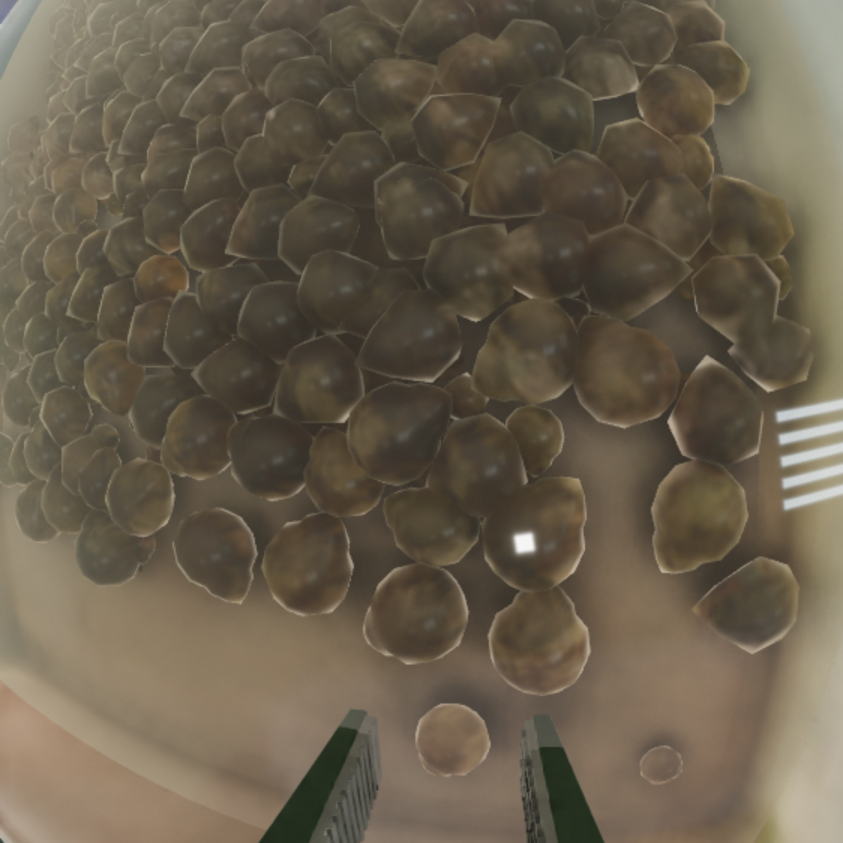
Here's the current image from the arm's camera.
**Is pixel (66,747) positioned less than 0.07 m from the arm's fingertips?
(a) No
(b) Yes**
(a) No

